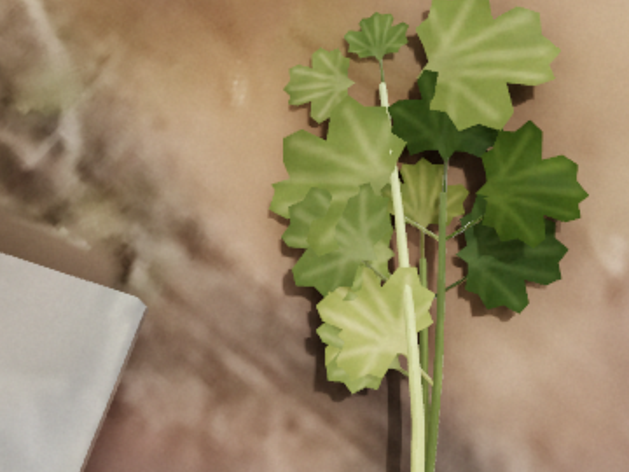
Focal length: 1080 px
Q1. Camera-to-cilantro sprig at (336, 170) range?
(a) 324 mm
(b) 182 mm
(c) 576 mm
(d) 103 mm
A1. (b)

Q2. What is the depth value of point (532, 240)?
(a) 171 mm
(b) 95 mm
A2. (a)

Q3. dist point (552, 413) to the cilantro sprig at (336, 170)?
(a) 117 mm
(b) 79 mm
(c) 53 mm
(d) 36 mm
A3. (c)

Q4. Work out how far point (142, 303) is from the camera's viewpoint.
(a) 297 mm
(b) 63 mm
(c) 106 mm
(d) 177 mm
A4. (d)

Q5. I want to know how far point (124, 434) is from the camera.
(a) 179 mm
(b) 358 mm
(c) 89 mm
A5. (a)

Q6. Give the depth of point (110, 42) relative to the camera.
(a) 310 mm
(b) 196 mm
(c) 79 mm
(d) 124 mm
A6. (b)

